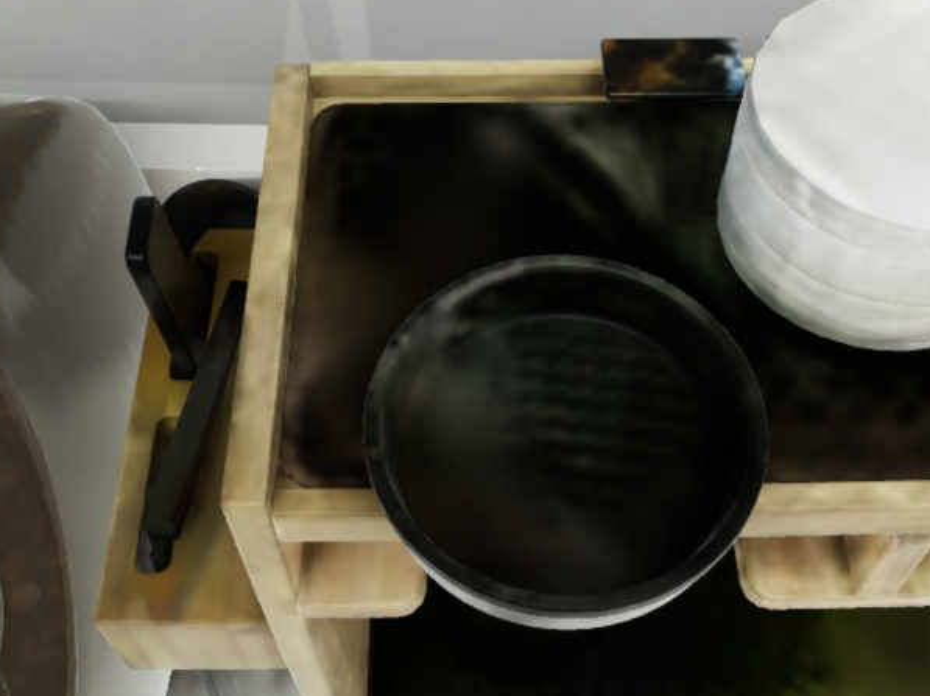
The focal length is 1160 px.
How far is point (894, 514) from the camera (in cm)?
21.2
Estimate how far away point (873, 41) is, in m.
0.225
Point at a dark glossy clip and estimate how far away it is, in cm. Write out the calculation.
Position in the image: (675, 67)
Edges: (603, 69), (742, 67)
Size in pixels = sqrt((742 - 603)^2 + (69 - 67)^2) = 139 px
True size ≈ 3.2 cm
Depth = focal length * true size / size in pixels = 1160 * 3.2 / 139 = 26.7 cm
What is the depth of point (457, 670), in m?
0.372
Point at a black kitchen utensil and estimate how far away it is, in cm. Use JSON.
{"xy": [183, 449], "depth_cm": 27.2}
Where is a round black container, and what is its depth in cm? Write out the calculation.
Position in the image: (609, 404)
Edges: (426, 300), (701, 575)
Size in pixels = sqrt((701 - 426)^2 + (575 - 300)^2) = 389 px
True size ≈ 6.9 cm
Depth = focal length * true size / size in pixels = 1160 * 6.9 / 389 = 20.6 cm
